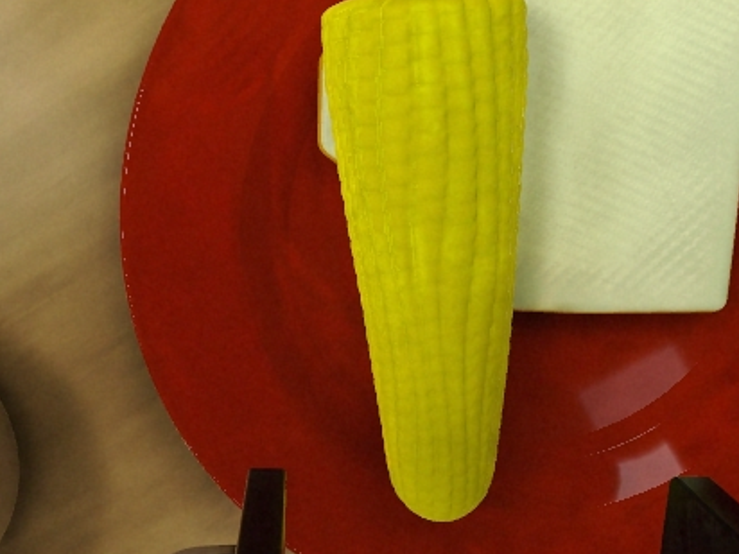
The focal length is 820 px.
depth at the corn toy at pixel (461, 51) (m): 0.18
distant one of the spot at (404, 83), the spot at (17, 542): spot at (17, 542)
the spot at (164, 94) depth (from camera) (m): 0.24
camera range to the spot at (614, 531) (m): 0.27
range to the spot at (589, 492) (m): 0.28
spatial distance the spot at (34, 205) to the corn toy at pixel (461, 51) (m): 0.15
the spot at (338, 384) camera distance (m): 0.27
